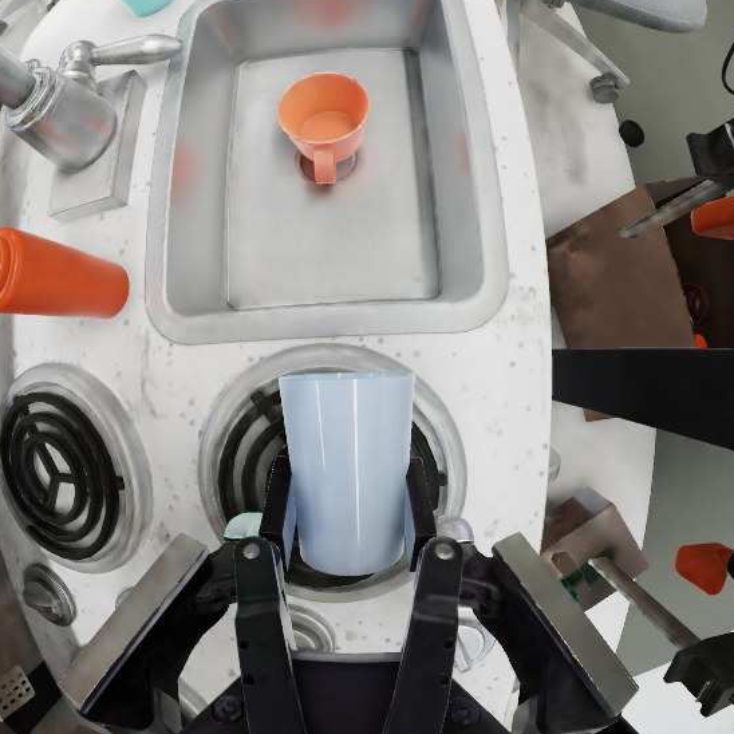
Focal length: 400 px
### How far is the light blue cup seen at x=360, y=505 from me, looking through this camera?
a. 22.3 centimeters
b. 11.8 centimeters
b

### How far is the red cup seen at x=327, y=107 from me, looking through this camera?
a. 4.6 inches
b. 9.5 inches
b

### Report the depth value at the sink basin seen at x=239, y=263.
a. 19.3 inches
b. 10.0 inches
b

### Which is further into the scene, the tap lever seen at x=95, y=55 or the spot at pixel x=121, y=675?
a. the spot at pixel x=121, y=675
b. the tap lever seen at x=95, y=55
b

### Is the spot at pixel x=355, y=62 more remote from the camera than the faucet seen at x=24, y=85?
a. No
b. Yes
b

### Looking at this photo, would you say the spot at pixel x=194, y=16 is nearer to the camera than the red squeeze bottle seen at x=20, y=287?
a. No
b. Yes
a

